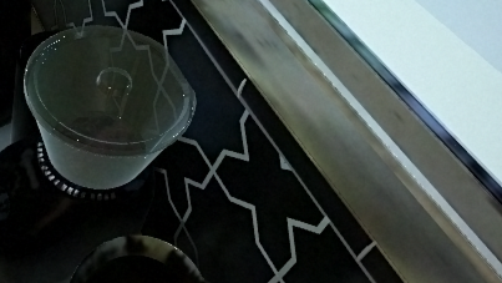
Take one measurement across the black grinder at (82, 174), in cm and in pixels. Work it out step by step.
Real span ≈ 15.9 cm
Endpoints: (12, 143), (150, 205)
Span in the image = √((150 - 12)² + (205 - 143)²) = 151 px
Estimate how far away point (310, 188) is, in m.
0.366
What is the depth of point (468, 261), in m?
0.337
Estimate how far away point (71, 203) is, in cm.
48.4
